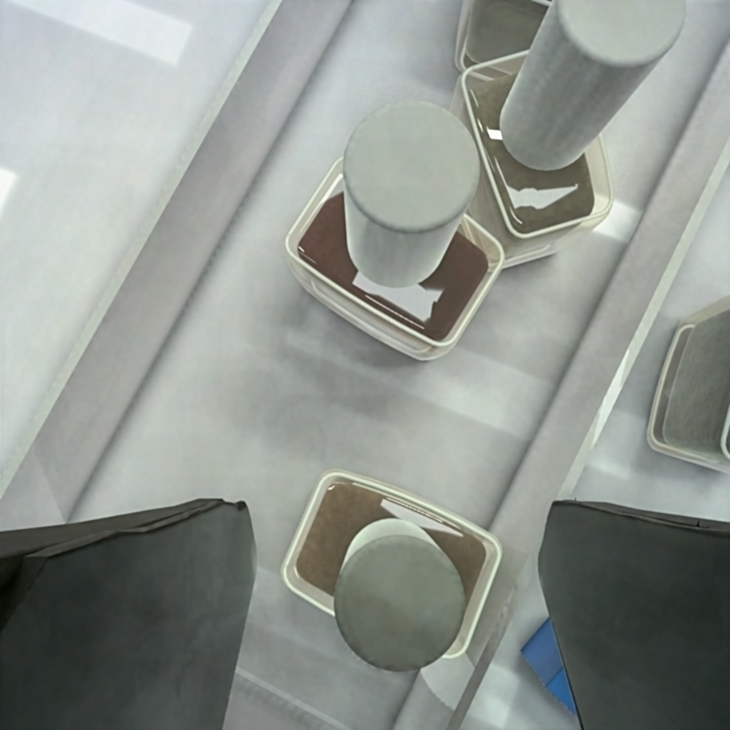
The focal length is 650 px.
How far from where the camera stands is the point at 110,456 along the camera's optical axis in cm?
13.6

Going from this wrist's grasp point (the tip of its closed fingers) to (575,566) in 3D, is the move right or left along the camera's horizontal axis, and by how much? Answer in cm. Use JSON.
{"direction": "right", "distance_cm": 2.1}

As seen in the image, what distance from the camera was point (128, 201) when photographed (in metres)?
0.141

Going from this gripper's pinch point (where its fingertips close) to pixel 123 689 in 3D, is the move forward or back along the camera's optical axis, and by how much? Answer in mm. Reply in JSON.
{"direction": "back", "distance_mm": 39}

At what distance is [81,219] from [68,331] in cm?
2.5

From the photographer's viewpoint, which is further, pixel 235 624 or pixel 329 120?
pixel 329 120

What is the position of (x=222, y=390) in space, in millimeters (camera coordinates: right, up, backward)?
(-30, -5, -137)

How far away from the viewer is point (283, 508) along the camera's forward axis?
0.135 meters

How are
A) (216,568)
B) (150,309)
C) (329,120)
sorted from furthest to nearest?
(329,120) → (150,309) → (216,568)

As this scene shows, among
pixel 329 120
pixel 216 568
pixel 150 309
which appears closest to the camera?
pixel 216 568

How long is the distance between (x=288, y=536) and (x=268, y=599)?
13mm

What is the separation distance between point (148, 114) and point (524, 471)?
4.37 inches

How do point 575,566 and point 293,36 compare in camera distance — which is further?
point 293,36

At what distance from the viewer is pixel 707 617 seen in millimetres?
47

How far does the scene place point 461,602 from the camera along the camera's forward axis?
73 mm

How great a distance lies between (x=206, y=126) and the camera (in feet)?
0.360

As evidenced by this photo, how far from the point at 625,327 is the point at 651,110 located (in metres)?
0.061

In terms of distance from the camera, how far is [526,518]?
0.370 feet

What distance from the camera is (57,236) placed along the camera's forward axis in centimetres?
14.1

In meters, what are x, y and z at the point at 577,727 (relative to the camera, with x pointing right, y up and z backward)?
(0.042, -0.072, -0.130)

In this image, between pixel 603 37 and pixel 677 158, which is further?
pixel 677 158

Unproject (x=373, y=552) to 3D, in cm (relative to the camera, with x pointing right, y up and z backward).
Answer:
(0.1, -2.1, -7.4)

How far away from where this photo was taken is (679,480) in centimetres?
13.5

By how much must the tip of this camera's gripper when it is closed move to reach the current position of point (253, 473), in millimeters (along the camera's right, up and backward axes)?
(-27, -7, -53)

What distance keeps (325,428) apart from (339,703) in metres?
0.055

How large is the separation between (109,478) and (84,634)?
0.105 meters

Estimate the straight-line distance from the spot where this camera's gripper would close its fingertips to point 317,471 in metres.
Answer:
0.055
